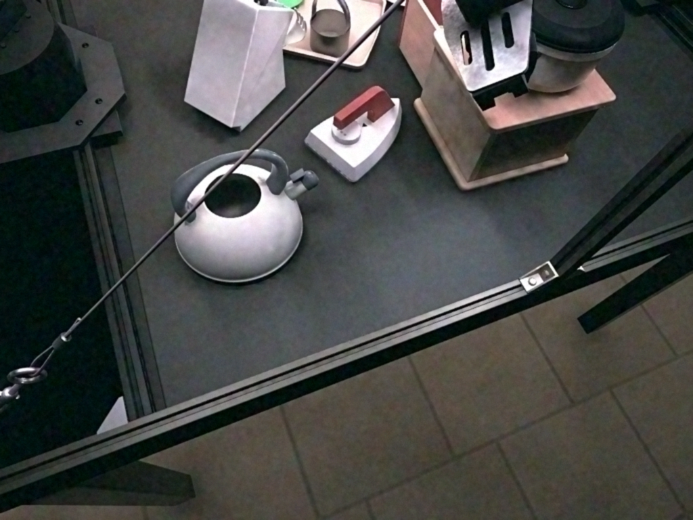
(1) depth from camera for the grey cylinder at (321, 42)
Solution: about 0.635 m
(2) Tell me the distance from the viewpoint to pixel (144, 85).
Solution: about 0.615 m
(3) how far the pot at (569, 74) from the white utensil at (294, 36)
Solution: about 0.305 m
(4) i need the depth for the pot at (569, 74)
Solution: about 0.477 m
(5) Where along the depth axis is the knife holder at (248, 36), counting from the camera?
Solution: about 0.514 m
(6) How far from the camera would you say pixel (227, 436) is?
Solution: about 1.147 m
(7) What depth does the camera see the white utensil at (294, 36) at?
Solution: about 0.570 m
